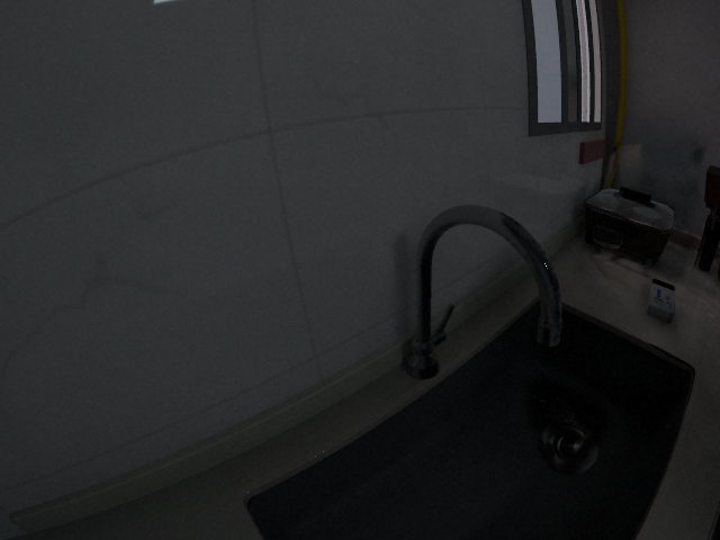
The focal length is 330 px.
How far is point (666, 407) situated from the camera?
436 millimetres

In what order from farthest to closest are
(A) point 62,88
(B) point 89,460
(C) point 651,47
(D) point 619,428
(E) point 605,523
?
(C) point 651,47, (D) point 619,428, (E) point 605,523, (B) point 89,460, (A) point 62,88

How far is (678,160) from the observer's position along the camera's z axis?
70.9cm

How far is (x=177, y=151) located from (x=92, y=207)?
0.096 metres

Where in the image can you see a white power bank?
(665, 305)

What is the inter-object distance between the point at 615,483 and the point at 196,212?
825 millimetres

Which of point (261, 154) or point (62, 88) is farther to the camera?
point (261, 154)

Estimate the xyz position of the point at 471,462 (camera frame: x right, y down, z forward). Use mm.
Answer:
(220, 379, 550)

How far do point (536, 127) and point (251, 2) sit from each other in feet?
1.953

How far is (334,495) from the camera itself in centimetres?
49.7

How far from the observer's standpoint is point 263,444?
1.389ft

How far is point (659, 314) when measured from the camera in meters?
0.513

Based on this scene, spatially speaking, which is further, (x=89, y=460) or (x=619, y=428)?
(x=619, y=428)

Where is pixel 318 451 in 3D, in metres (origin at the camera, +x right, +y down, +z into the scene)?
(-0.057, 0.252, 0.411)

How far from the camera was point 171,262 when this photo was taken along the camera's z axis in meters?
0.294

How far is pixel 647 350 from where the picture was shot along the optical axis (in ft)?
1.581

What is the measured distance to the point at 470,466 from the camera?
1.785 feet

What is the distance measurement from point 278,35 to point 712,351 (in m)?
0.924

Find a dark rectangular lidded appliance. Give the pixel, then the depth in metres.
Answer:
[610,230], 0.752 metres
